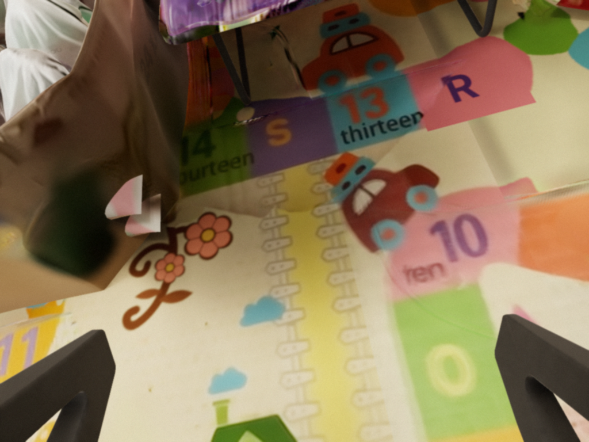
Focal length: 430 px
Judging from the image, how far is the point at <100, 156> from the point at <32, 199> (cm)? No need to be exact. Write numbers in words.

nine centimetres

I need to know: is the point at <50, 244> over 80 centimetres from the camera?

no

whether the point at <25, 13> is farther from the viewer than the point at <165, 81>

no

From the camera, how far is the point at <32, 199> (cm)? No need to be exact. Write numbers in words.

forty-one centimetres

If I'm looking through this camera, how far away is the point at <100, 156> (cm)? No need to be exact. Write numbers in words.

forty-seven centimetres

